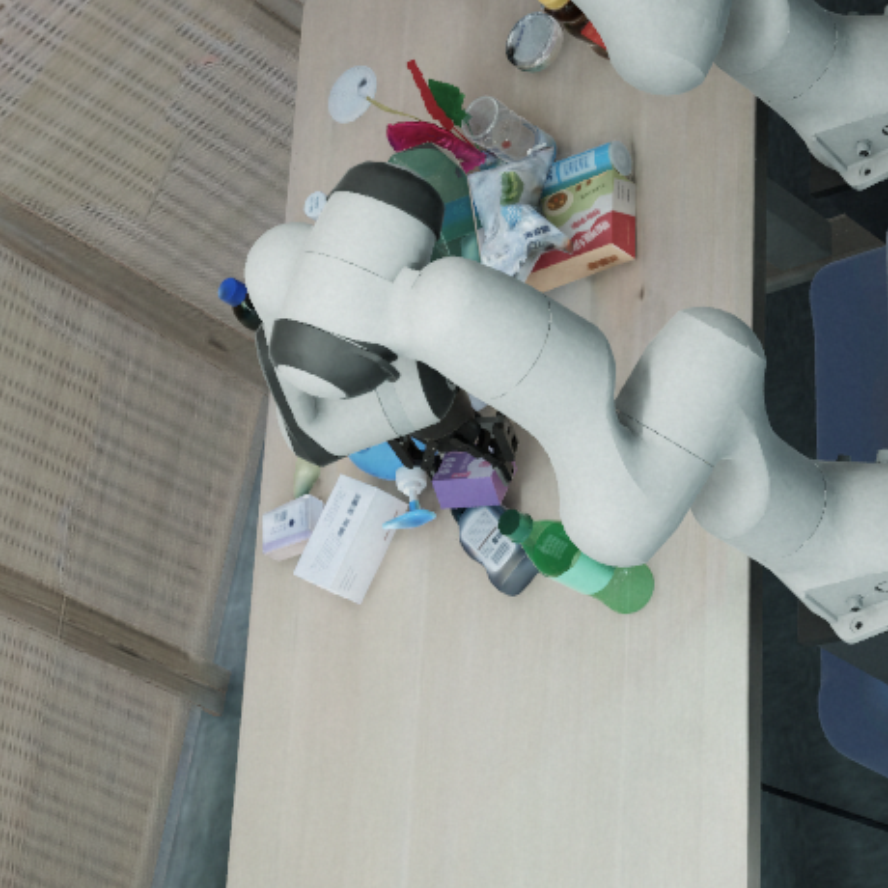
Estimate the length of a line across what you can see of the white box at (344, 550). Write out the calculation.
Actual span ≈ 12.7 cm
Edge pixels: (326, 589), (376, 486)
Apparent span = sqrt((376 - 326)^2 + (589 - 486)^2) = 114 px
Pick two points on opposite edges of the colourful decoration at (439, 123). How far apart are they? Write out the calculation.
Actual span ≈ 9.0 cm
Edge pixels: (396, 151), (464, 108)
Apparent span = sqrt((464 - 396)^2 + (151 - 108)^2) = 80 px
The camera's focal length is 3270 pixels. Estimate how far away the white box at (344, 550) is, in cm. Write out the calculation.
Distance from the camera = focal length * actual span / apparent span = 3270 * 12.7 / 114 = 364.3 cm
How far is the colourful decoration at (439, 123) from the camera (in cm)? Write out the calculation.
Distance from the camera = focal length * actual span / apparent span = 3270 * 9.0 / 80 = 367.9 cm
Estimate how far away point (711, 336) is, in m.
2.961
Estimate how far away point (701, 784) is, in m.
3.277
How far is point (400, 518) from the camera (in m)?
3.617
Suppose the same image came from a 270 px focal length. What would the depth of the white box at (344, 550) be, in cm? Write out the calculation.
Distance from the camera = focal length * actual span / apparent span = 270 * 12.7 / 114 = 30.1 cm
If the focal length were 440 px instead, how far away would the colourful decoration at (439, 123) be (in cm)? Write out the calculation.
Distance from the camera = focal length * actual span / apparent span = 440 * 9.0 / 80 = 49.5 cm
